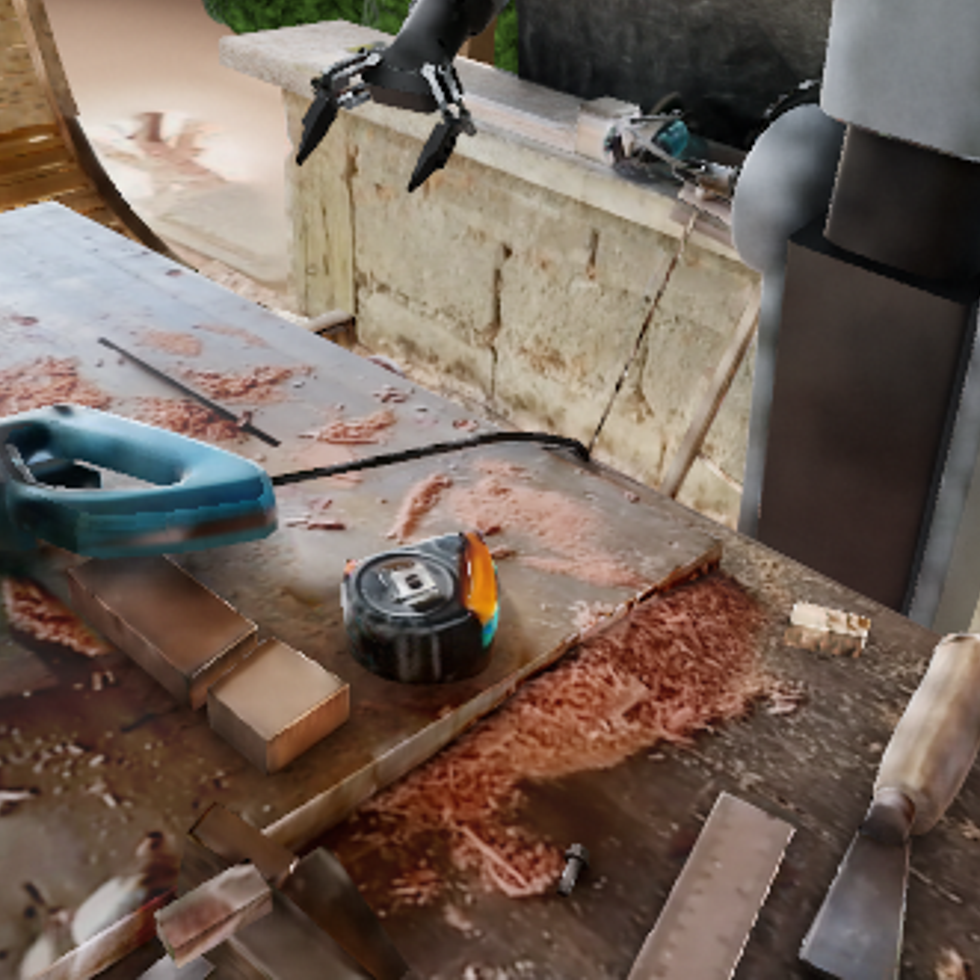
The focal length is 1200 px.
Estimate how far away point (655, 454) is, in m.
2.279
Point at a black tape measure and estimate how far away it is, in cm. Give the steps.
Position in the image: (451, 608)
Edges: (343, 630), (500, 598)
Span in the image = sqrt((500 - 343)**2 + (630 - 598)**2) = 160 px
Physical span ~ 8.4 cm
Depth = focal length * physical span / span in the image = 1200 * 8.4 / 160 = 63.0 cm
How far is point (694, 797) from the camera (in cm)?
59.3
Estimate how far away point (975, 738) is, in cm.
59.8
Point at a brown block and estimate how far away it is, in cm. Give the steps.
Position in the image: (137, 617)
Edges: (124, 652), (192, 576)
Span in the image = sqrt((192 - 124)**2 + (652 - 576)**2) = 102 px
Physical span ~ 5.3 cm
Depth = focal length * physical span / span in the image = 1200 * 5.3 / 102 = 62.4 cm
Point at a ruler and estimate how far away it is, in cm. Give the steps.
Position in the image: (694, 925)
Edges: (675, 884), (752, 923)
Span in the image = sqrt((752 - 675)**2 + (923 - 884)**2) = 86 px
Physical span ~ 3.7 cm
Depth = focal length * physical span / span in the image = 1200 * 3.7 / 86 = 51.6 cm
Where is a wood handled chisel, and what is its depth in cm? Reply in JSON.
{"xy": [940, 706], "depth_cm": 60.3}
